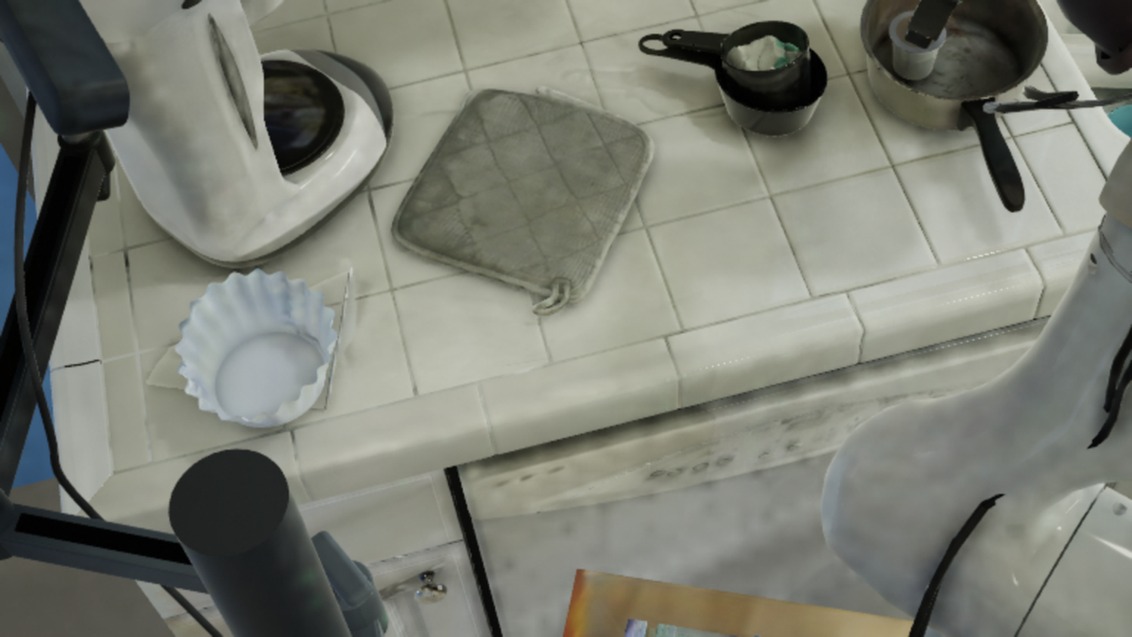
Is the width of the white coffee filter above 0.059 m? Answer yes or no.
Yes.

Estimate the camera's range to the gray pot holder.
1.40 m.

